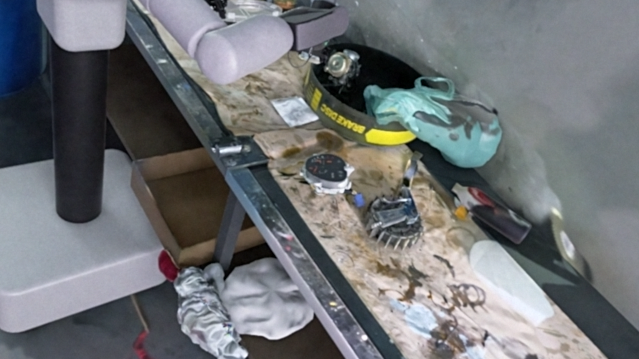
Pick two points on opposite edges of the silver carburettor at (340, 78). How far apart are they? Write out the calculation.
True span ≈ 11.7 cm
Edge pixels: (339, 94), (343, 53)
Span in pixels = √((343 - 339)² + (94 - 53)²) = 41 px
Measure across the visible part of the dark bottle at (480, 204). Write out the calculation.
True span ≈ 22.3 cm
Edge pixels: (454, 186), (526, 235)
Span in pixels = √((526 - 454)² + (235 - 186)²) = 87 px
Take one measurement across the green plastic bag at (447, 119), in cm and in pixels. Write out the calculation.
True span ≈ 34.6 cm
Edge pixels: (389, 88), (496, 146)
Span in pixels = √((496 - 389)² + (146 - 88)²) = 122 px
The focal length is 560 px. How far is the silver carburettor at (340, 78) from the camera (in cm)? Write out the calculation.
Depth = focal length × true span / span in pixels = 560 × 11.7 / 41 = 159.8 cm
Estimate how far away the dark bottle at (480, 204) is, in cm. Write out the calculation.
Depth = focal length × true span / span in pixels = 560 × 22.3 / 87 = 143.5 cm
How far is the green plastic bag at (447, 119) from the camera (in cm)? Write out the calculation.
Depth = focal length × true span / span in pixels = 560 × 34.6 / 122 = 158.8 cm
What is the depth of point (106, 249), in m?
1.666
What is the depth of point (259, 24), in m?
0.976
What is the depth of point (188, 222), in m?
1.730
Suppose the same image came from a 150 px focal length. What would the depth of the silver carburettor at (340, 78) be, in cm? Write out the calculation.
Depth = focal length × true span / span in pixels = 150 × 11.7 / 41 = 42.8 cm
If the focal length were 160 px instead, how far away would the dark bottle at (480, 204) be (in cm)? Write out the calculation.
Depth = focal length × true span / span in pixels = 160 × 22.3 / 87 = 41.0 cm
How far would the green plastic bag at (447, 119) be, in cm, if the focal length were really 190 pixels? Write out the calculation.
Depth = focal length × true span / span in pixels = 190 × 34.6 / 122 = 53.9 cm
